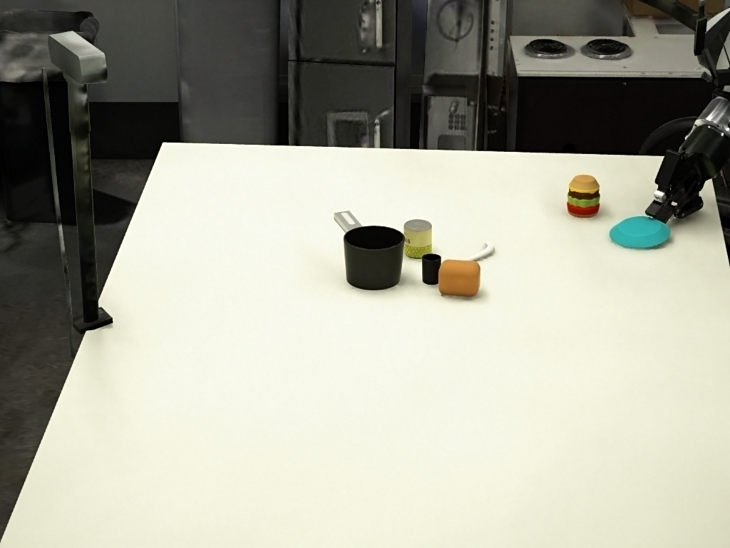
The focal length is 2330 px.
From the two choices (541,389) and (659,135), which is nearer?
(541,389)

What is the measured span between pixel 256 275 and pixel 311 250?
0.129 meters

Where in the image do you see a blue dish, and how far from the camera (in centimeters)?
(641, 227), 366.4 centimeters

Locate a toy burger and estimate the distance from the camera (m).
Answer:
[587,195], 3.737 m

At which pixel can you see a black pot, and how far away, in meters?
(384, 245), 3.542 meters

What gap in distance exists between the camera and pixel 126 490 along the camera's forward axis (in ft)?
9.574

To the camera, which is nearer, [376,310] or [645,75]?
[376,310]

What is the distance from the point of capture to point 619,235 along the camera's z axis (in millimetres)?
3657

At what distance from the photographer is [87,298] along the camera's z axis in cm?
334.8

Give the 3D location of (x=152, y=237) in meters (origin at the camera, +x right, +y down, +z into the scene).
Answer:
(-0.335, -0.058, 3.670)

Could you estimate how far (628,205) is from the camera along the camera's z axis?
380.7cm

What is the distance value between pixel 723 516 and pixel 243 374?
721 mm

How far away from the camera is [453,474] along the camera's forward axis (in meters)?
2.961

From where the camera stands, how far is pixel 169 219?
12.264ft

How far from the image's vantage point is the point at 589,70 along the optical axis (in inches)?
217.24

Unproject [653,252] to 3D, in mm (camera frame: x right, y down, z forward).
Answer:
(449, -34, 3628)

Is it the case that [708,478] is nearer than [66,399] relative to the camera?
Yes

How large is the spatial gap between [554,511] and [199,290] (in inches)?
32.36

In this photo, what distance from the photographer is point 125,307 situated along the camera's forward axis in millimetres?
3423

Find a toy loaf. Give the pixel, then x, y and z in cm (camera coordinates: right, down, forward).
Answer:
(467, 275), at (15.1, 0.3, 344.3)

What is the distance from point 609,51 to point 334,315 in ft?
7.777
